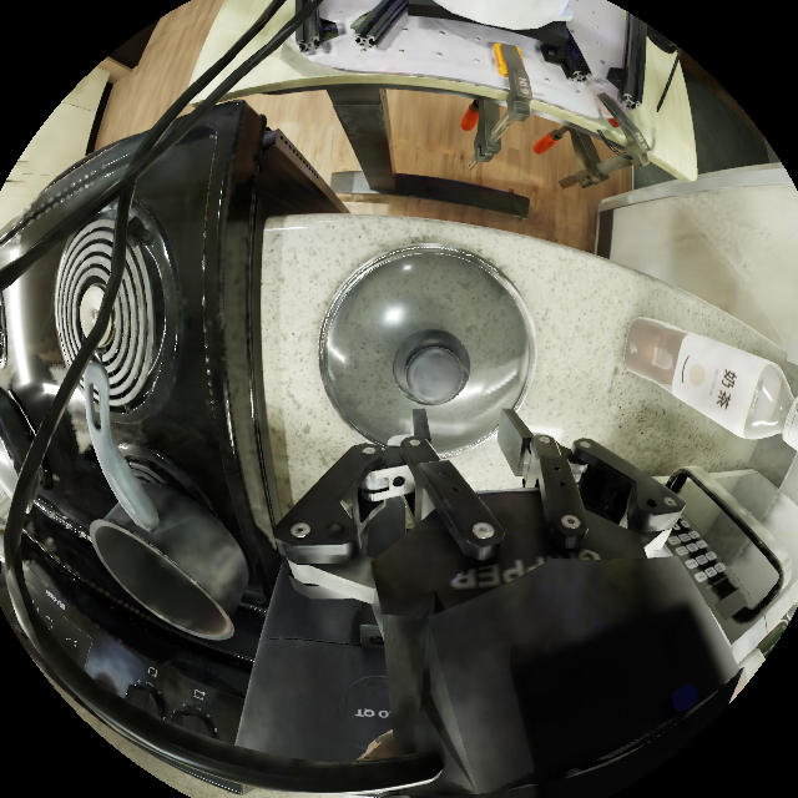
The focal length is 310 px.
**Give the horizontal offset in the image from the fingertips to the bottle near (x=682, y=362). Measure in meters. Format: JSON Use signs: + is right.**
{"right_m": 0.195}

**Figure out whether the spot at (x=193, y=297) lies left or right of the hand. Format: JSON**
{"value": "left"}

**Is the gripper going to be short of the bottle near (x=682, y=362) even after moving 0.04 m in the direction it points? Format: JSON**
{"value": false}

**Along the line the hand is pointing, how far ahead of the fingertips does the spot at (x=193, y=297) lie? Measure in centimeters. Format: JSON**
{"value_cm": 5.7}

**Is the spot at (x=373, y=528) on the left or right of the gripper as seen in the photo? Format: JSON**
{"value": "left"}

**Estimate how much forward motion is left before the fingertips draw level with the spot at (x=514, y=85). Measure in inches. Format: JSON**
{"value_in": 4.4}

